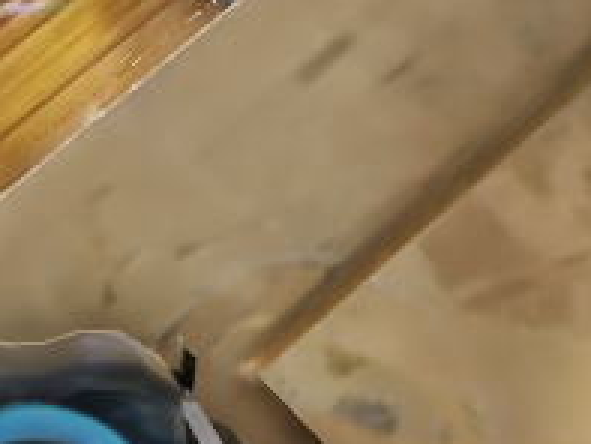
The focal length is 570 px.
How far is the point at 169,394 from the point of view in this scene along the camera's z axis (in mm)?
114

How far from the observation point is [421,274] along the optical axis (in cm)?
17.6

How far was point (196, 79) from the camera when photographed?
0.156 meters

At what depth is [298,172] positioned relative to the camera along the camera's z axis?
16.9 centimetres

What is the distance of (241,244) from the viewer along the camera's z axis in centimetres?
16.5

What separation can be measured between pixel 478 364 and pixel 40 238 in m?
0.122

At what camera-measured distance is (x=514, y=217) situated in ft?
0.602

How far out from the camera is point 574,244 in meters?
0.190

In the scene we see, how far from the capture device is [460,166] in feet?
0.613

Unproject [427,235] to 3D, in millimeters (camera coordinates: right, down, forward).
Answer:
(27, 5, 175)

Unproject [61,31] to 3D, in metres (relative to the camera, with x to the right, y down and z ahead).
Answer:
(-0.331, -0.275, 0.790)

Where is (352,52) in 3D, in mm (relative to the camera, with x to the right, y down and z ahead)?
(8, -42, 172)

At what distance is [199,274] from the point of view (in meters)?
0.161

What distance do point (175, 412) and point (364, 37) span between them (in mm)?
108
